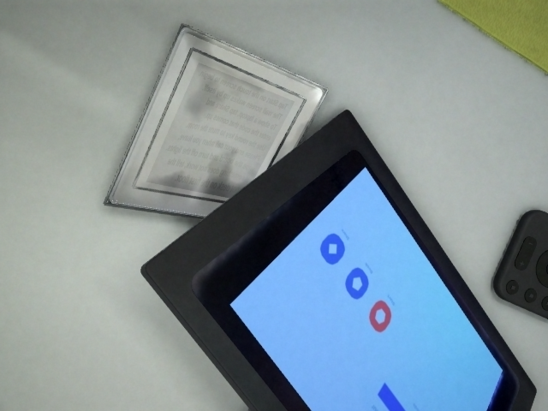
<question>From this vantage point, how far off is the dark tablet located at column 395, row 332? No need to be exact.</question>
<answer>11 in</answer>
<question>What's the camera depth reading for the clear flat square located at column 239, row 104? No need to be exact.</question>
<answer>12 in</answer>
<question>The point at column 163, row 336 is how far from the camera? No need to be exact.</question>
<answer>13 in</answer>
<question>What distance is the point at column 153, row 220 from the camera at? No need to be exact.</question>
<answer>13 in</answer>
<question>I'd like the distance from the camera to the point at column 228, row 219. No need to be exact.</question>
<answer>10 in</answer>
<question>Find the distance between the clear flat square located at column 239, row 104 and the dark tablet located at column 395, row 332. No need to be exact.</question>
<answer>8 in</answer>
<question>Which one is more in the foreground, the point at column 323, row 378 or the point at column 74, row 368?</question>
<answer>the point at column 323, row 378</answer>
<question>What's the distance to the point at column 485, row 351 from the camera position? No need to be exact.</question>
<answer>13 in</answer>
